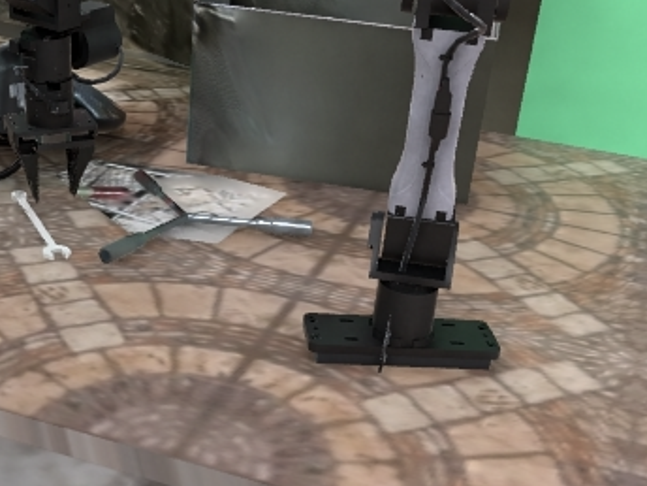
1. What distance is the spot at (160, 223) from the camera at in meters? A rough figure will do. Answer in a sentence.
The spot at (160, 223) is at a depth of 1.3m.
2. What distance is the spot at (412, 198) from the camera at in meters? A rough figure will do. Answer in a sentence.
The spot at (412, 198) is at a depth of 1.0m.
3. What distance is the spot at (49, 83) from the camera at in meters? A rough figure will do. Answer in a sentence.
The spot at (49, 83) is at a depth of 1.2m.
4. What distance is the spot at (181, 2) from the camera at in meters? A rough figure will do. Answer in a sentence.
The spot at (181, 2) is at a depth of 2.0m.
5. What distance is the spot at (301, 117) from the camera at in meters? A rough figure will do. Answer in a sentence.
The spot at (301, 117) is at a depth of 1.5m.
